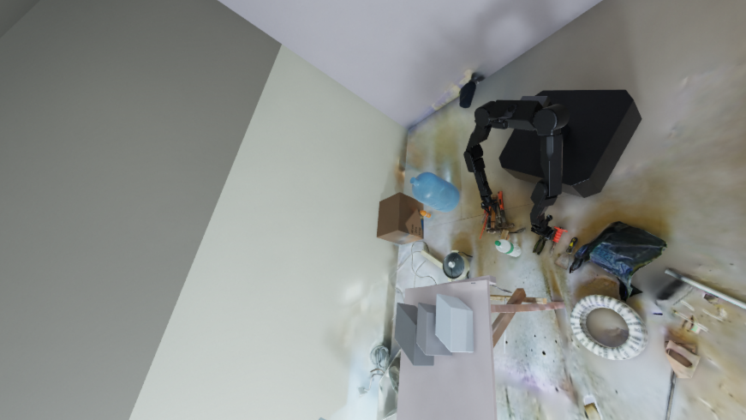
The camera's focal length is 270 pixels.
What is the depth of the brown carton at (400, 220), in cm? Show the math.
Real size ~ 54.0 cm
Edge pixels: (400, 192), (400, 244)
Apparent size = 244 - 192 = 52 px
Distance from the camera = focal length * real size / apparent size = 270 * 54.0 / 52 = 280.4 cm
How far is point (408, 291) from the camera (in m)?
1.48
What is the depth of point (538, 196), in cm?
151.9
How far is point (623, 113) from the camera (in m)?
1.50
